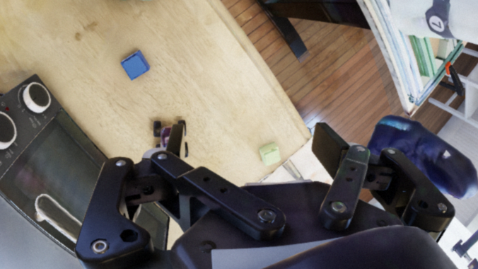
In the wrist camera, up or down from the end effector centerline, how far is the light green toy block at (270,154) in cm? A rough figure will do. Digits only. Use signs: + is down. 16
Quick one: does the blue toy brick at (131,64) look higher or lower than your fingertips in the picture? higher
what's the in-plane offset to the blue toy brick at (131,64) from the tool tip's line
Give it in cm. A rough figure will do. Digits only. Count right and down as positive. (-13, -1)
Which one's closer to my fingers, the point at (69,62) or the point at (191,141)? point at (191,141)
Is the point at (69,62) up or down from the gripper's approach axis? up
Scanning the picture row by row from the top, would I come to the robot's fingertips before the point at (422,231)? yes
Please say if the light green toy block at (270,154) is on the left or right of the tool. right
